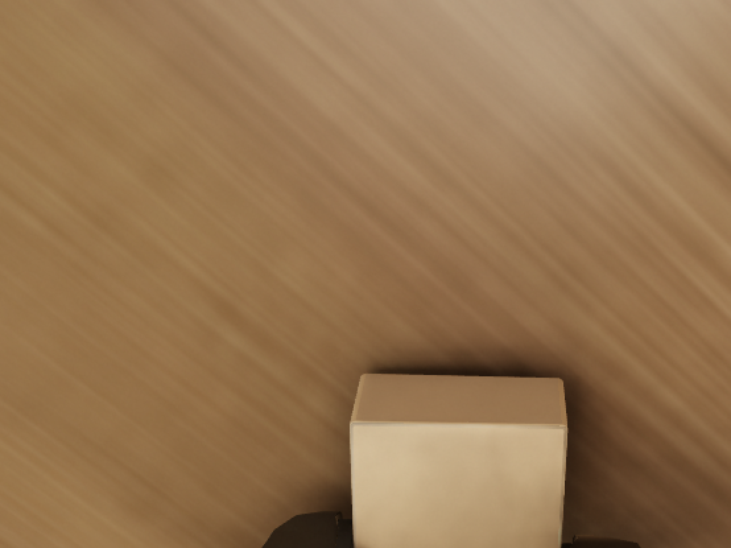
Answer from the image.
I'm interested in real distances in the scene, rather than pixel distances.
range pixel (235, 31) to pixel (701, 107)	6.3 cm
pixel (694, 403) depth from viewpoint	17.8 cm
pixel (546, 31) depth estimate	15.9 cm
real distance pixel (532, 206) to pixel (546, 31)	2.5 cm
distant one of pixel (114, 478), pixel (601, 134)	pixel (114, 478)
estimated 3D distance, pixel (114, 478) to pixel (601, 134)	9.2 cm
